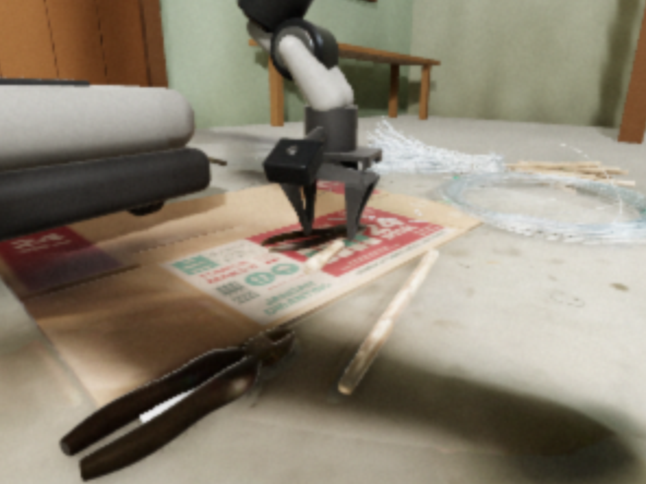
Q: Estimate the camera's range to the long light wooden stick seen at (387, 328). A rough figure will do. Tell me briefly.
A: Approximately 35cm.
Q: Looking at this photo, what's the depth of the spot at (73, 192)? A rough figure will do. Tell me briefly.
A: Somewhere near 49cm.
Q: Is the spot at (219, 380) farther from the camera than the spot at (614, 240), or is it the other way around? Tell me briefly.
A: Looks like the spot at (614, 240).
